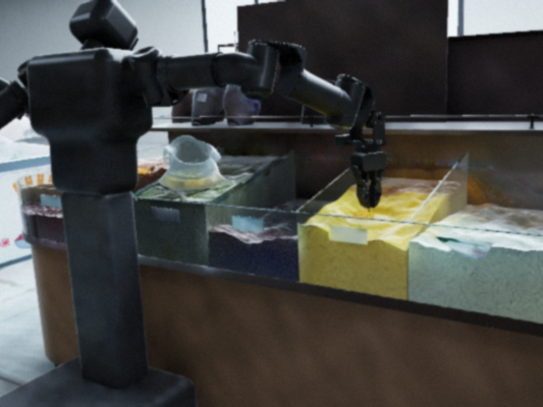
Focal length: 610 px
How much distance separates the camera from point (77,370)? Use metres.
1.88

How much distance separates the camera from point (429,155)? Use metres.
1.89

Which has more distance from the camera: point (34,363) or point (321,1)?
point (34,363)

Find the real distance, not the image one, between point (283,19) and point (107,274). Use metres.
1.11

Compute the depth of point (283,19) in camera coordinates. Use metres.
2.19

How far are point (408,165) and point (34,363) from each other? Use metres.
1.70

